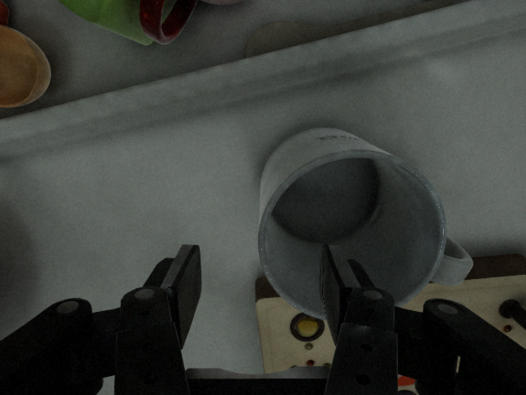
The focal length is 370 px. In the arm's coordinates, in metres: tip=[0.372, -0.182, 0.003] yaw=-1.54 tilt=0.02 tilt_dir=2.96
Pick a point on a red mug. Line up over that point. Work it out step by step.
Red mug: at (159, 31)
Spot straight below the gripper: (260, 250)
Gap right in the picture ≈ -0.048 m
Gap up in the picture ≈ 0.095 m
Picture right, in the arm's axes = (cos(yaw), sin(yaw)) = (cos(-1.54), sin(-1.54)) = (0.031, -1.000)
Picture up, in the arm's axes = (-sin(yaw), cos(yaw)) = (1.000, 0.031)
Move = gap right × picture right + gap up × picture up = -0.048 × (0.031, -1.000) + 0.095 × (1.000, 0.031) = (0.094, 0.051) m
New position = tip + move = (0.372, -0.182) + (0.094, 0.051) = (0.466, -0.131) m
Length of the move = √(0.094² + 0.051²) = 0.107 m
Already lined up (within 0.02 m)? 0.107 ≥ 0.02, so no
